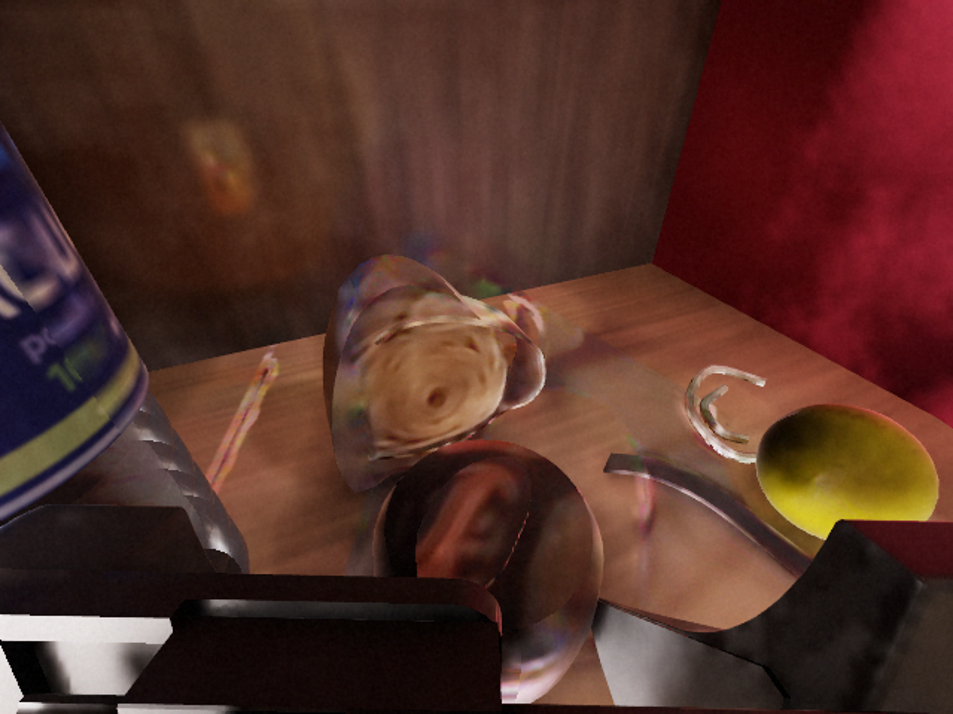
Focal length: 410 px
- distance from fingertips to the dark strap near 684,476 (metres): 0.13
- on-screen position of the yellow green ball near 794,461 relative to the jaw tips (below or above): above
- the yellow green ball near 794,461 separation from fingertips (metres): 0.14
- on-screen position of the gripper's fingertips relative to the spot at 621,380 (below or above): below
